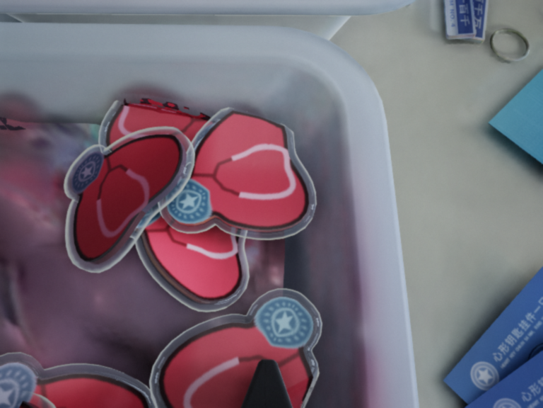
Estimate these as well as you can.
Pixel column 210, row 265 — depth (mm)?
144mm.
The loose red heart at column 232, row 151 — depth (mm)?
144mm.
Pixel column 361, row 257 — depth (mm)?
121mm.
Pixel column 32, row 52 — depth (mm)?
147mm.
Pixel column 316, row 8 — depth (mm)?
160mm.
